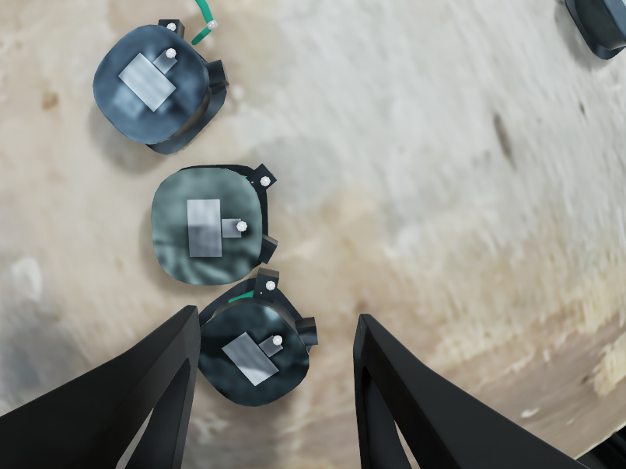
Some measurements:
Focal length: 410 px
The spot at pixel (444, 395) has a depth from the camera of 0.066 m.
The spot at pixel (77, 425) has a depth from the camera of 0.047 m.
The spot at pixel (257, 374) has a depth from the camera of 0.121 m.
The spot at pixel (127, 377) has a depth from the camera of 0.064 m.
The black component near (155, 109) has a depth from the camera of 0.106 m.
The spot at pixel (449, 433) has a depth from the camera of 0.054 m.
